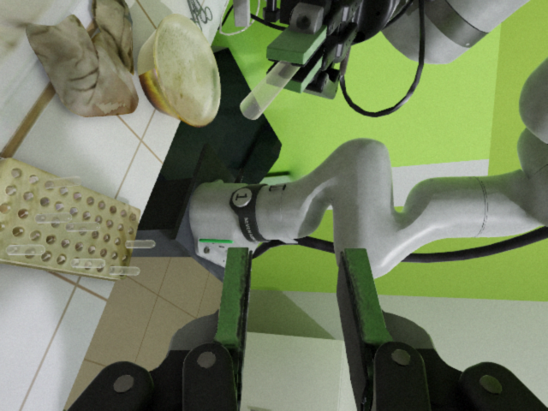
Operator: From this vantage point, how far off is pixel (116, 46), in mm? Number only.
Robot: 607
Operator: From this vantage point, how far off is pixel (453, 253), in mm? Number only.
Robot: 766
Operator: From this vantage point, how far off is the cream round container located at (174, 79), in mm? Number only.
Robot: 691
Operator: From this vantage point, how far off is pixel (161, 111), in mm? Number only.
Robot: 705
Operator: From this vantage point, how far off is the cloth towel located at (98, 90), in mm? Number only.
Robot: 559
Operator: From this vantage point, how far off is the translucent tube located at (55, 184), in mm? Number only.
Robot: 470
